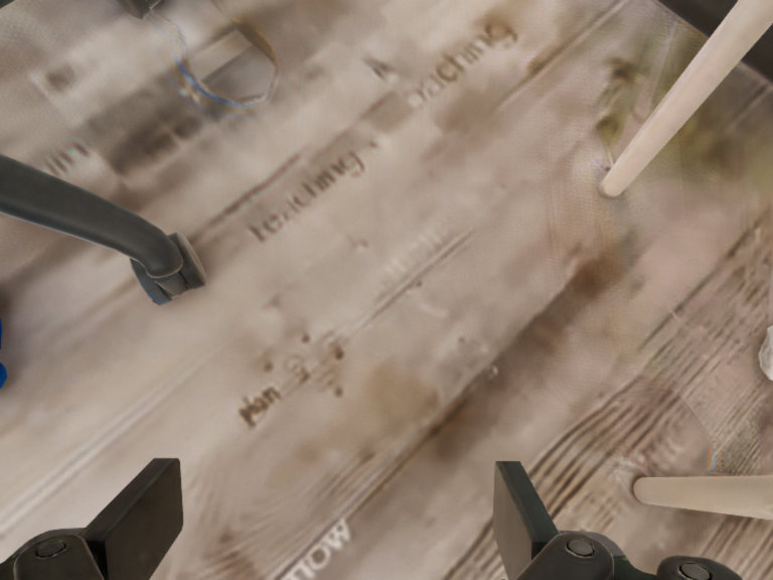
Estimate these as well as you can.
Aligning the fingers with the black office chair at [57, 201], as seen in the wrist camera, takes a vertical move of 8.4 centimeters up.
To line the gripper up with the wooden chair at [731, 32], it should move 24.8 centimeters to the right and 19.8 centimeters up.
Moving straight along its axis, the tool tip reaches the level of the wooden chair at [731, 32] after 23.9 centimeters.
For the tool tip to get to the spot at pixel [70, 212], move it 25.0 centimeters to the left, 7.5 centimeters up and 29.4 centimeters forward.
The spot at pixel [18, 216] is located 42.3 centimeters from the end effector's fingertips.
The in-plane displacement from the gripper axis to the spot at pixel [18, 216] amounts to 29.4 centimeters to the left and 7.2 centimeters up.
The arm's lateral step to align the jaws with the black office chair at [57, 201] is 25.9 centimeters to the left.
